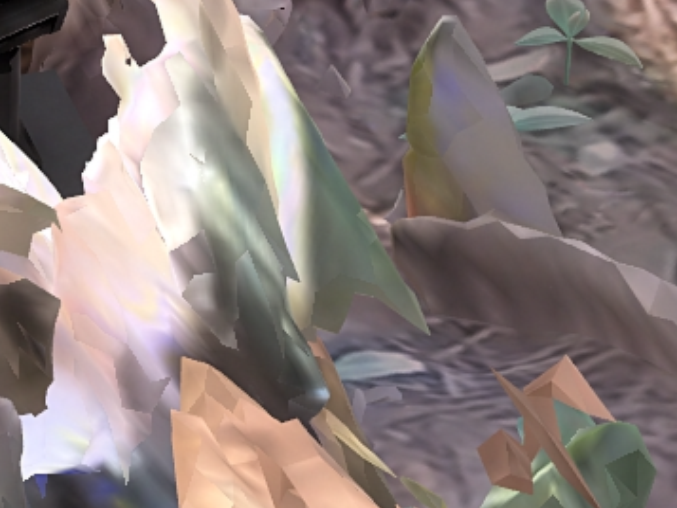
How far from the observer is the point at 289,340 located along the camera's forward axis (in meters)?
2.160

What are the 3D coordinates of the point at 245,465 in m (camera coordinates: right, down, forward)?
(-0.025, 0.057, 1.555)

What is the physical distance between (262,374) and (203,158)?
3.29 inches

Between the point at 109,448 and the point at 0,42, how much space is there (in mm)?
535

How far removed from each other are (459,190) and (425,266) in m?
0.041

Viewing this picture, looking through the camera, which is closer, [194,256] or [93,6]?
[194,256]

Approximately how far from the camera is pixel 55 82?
2780 millimetres

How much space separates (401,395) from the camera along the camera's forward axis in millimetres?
2748

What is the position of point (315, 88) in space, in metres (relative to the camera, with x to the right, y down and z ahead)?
(-0.011, -0.083, 2.914)

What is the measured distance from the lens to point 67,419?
7.074 ft

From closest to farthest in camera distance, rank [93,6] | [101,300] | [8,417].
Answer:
[8,417] < [101,300] < [93,6]

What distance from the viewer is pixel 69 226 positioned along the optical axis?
2167 millimetres

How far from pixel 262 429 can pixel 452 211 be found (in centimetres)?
126.4

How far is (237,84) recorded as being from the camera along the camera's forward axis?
2174 millimetres

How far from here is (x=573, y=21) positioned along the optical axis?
116.01 inches

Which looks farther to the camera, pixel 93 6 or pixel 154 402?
pixel 93 6

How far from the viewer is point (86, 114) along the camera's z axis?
287.0 cm
